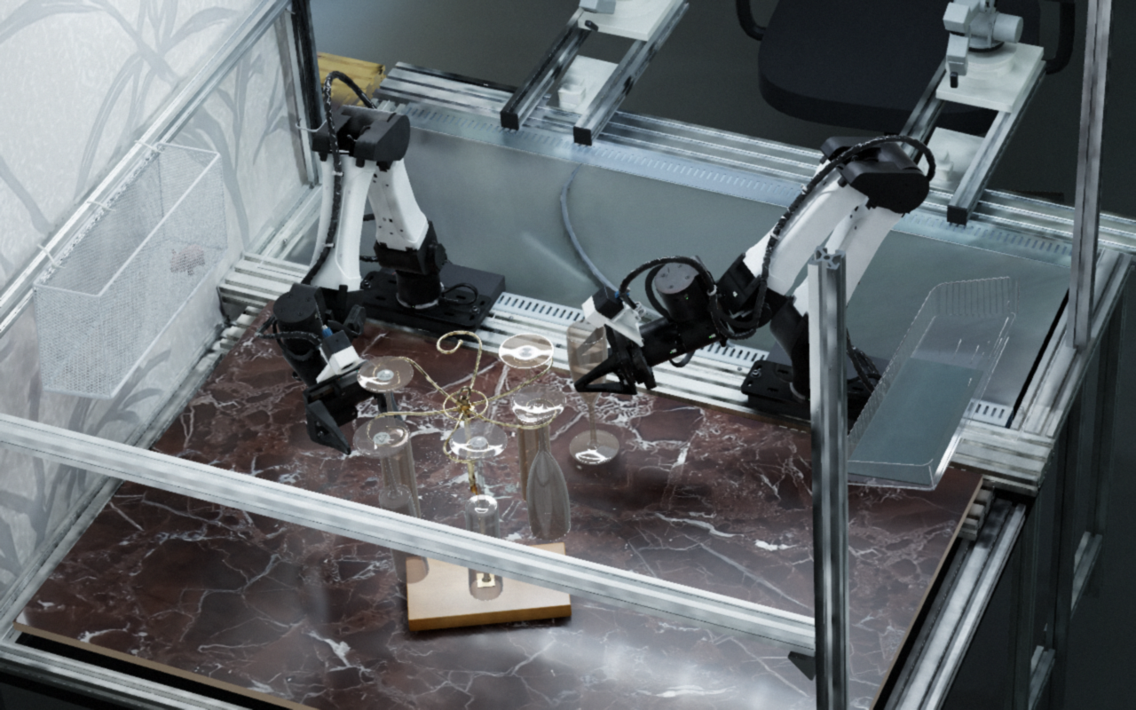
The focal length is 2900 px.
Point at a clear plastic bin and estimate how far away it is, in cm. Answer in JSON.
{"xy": [982, 330], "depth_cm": 363.3}
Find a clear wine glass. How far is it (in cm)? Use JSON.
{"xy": [587, 346], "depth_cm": 382.5}
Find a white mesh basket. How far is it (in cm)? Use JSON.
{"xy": [124, 266], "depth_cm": 377.0}
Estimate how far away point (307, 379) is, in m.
3.82
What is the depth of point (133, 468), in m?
3.45
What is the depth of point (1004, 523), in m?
3.92
